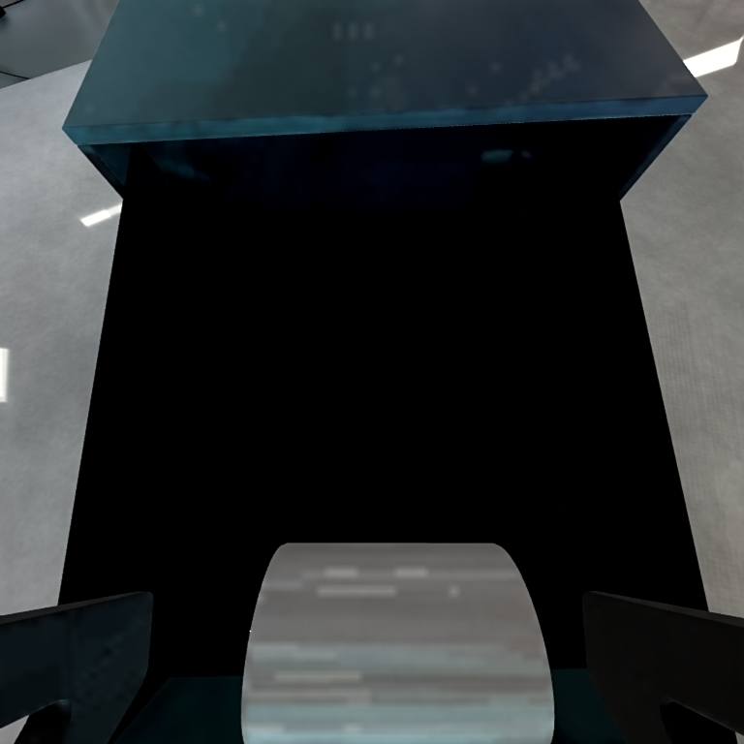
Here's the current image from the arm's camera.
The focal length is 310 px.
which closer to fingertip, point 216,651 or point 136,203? Point 216,651
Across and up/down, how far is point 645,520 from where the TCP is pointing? Right by 6.4 cm, then up by 1.4 cm
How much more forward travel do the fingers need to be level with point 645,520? 1.5 cm
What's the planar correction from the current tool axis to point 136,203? Left by 6.2 cm, then up by 9.4 cm
